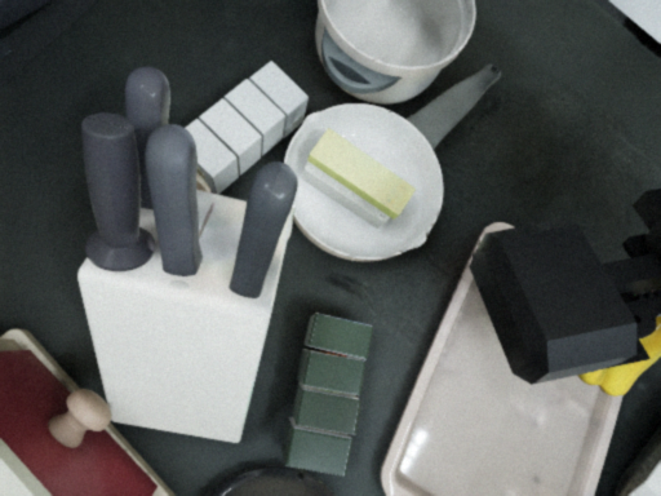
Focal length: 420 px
Looking at this photo, what's the depth of the grey handled knife seen at x=260, y=251? Measure in metres.
Answer:
0.141
What is the Euclidean distance between the grey handled knife seen at x=260, y=251 and the toy sharpening steel seen at x=123, y=165? Measure in metres.
Answer:
0.050
How much distance lies between point x=266, y=398 and point x=640, y=336, point to point? Measure in metres.
Answer:
0.214
